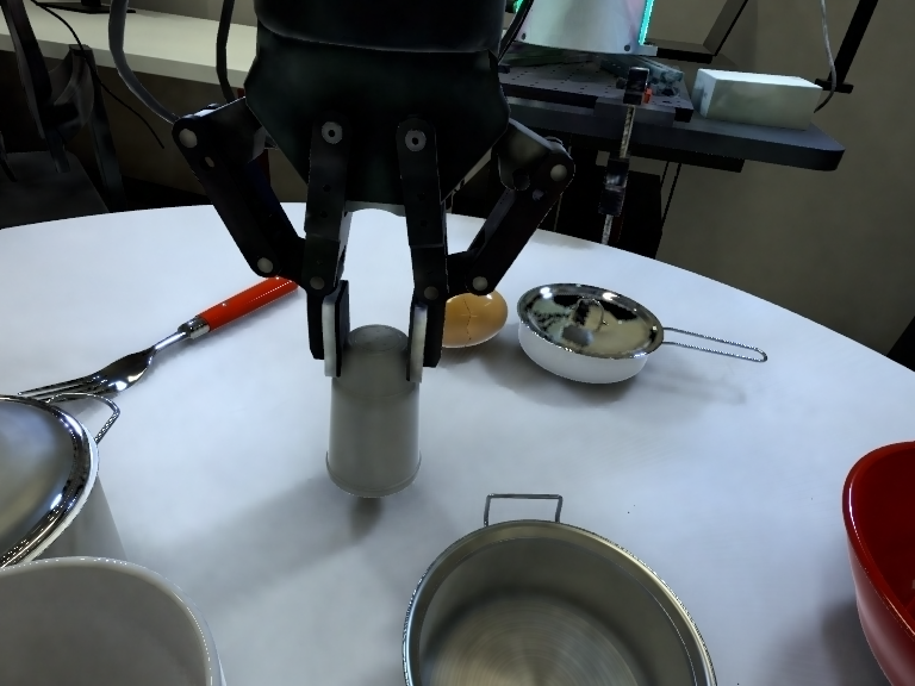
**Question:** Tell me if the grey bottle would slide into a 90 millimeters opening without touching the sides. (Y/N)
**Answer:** Y.

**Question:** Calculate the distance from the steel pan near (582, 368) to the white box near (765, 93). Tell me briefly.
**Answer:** Around 411 millimeters, point to point.

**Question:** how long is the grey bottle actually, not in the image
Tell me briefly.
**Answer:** Estimated 77 millimeters.

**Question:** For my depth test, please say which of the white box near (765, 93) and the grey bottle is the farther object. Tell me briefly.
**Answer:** Probably the white box.

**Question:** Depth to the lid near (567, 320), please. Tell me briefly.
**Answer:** The camera is 385 millimeters from the lid near (567, 320).

